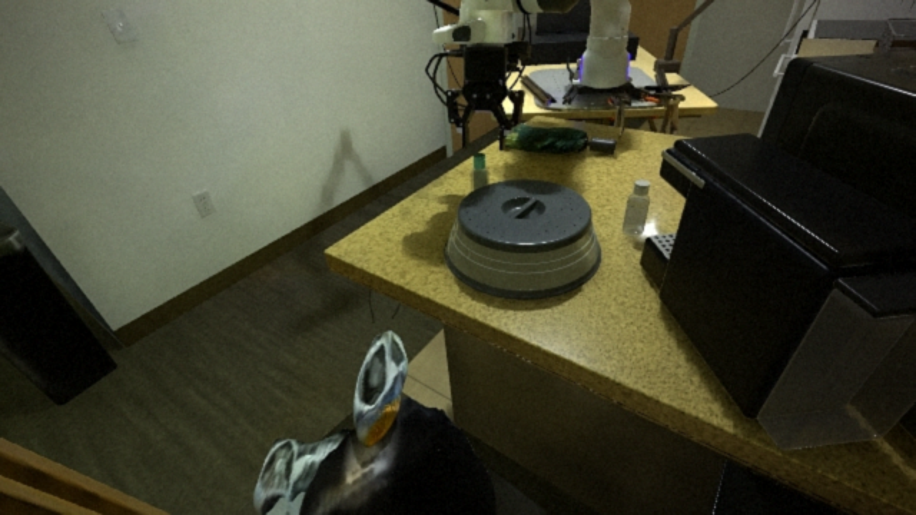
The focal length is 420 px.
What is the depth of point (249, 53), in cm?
185.4
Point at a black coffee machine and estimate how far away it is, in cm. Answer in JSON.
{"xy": [809, 364], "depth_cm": 36.1}
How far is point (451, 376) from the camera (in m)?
1.264
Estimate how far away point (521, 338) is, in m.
0.563
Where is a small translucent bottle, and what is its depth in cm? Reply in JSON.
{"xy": [634, 218], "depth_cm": 71.4}
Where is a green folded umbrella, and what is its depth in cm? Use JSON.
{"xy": [534, 140], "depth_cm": 104.1}
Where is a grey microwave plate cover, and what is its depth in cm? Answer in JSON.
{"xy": [510, 236], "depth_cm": 61.3}
